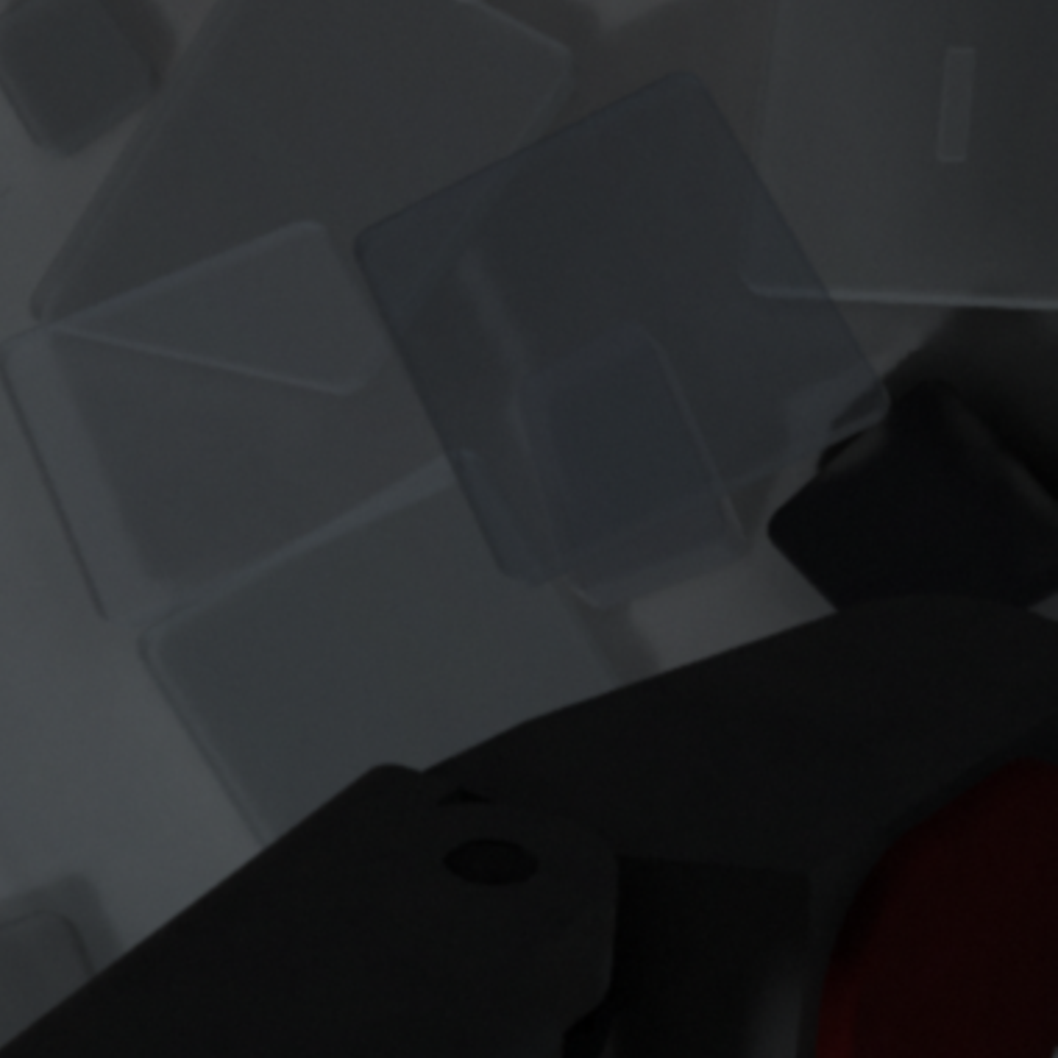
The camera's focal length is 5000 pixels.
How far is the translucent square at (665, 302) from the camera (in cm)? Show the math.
Actual span ≈ 3.4 cm
Opposite edges: (430, 420), (796, 237)
Apparent span = √((796 - 430)² + (420 - 237)²) = 409 px
Distance from the camera = focal length · actual span / apparent span = 5000 · 3.4 / 409 = 41.6 cm
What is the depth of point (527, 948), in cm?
30.4
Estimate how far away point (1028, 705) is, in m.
0.339
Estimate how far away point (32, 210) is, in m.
0.453
